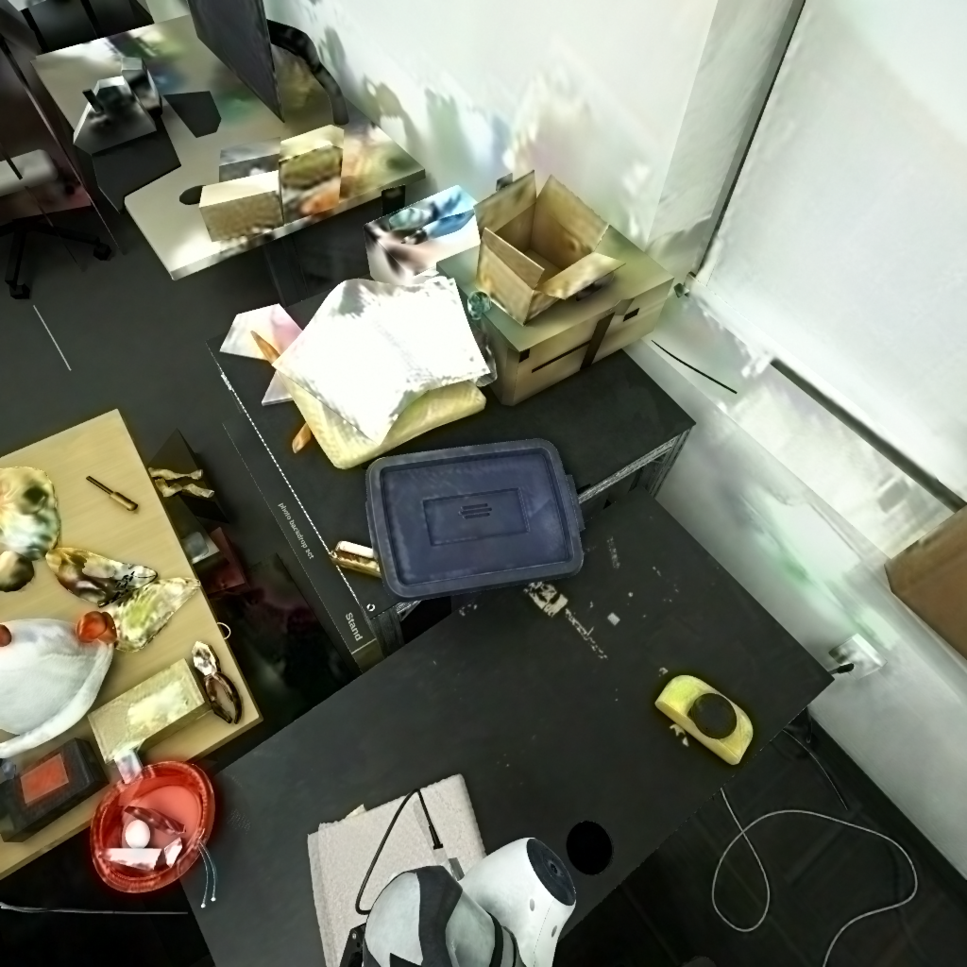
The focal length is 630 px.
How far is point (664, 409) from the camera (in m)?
1.33
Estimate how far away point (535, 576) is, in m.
1.12
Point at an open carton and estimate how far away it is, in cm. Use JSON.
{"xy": [550, 243], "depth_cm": 127.2}
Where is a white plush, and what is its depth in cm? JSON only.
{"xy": [33, 701], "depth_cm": 93.5}
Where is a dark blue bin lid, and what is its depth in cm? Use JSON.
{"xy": [414, 506], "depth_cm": 113.0}
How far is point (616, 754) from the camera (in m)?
1.05
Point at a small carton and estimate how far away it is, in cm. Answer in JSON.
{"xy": [158, 700], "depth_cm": 101.4}
